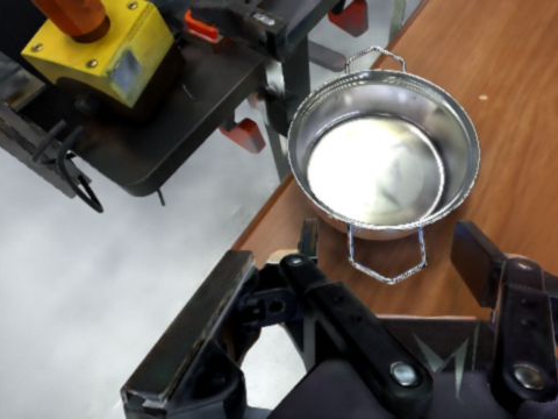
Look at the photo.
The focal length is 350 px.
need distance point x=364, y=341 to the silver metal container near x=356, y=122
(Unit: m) 0.170 meters
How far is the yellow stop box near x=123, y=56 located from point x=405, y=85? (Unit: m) 0.197 meters
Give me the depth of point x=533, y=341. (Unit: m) 0.075 meters
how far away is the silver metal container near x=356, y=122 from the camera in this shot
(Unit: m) 0.222 meters
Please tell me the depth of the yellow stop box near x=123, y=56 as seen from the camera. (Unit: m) 0.263 meters
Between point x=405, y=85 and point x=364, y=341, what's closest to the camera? Point x=364, y=341
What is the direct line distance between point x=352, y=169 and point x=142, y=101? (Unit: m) 0.185 meters
